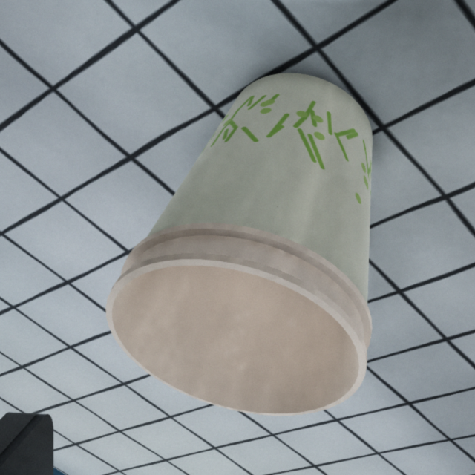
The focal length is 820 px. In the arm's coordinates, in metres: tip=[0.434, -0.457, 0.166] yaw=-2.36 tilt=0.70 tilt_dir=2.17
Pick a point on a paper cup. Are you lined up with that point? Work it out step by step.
Paper cup: at (243, 218)
Going straight down, the gripper lands at: (395, 18)
Gap right in the picture ≈ -0.028 m
Gap up in the picture ≈ -0.016 m
Picture right, in the arm's axes = (cos(yaw), sin(yaw)) = (cos(-2.36), sin(-2.36)) = (-0.710, -0.704)
Picture up, in the arm's axes = (-sin(yaw), cos(yaw)) = (0.704, -0.710)
Move = gap right × picture right + gap up × picture up = -0.028 × (-0.710, -0.704) + (-0.016) × (0.704, -0.710) = (0.009, 0.031) m
New position = tip + move = (0.434, -0.457) + (0.009, 0.031) = (0.443, -0.426) m
Distance to move = √(0.009² + 0.031²) = 0.032 m
Lined up (within 0.02 m)? 0.032 ≥ 0.02, so no
